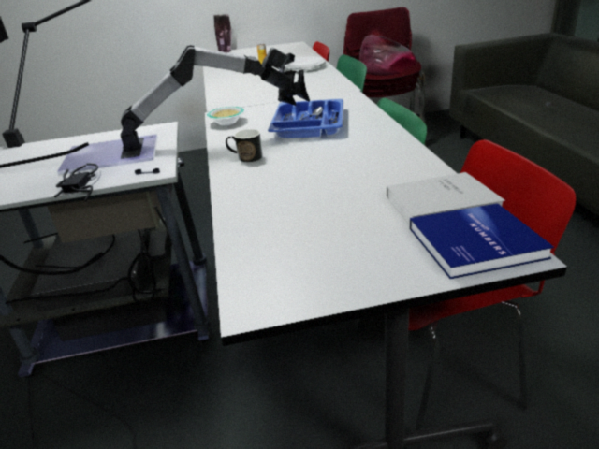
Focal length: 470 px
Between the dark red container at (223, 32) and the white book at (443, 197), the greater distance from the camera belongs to the dark red container.
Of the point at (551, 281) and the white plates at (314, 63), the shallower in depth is the point at (551, 281).
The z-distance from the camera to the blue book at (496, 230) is 3.6 feet.
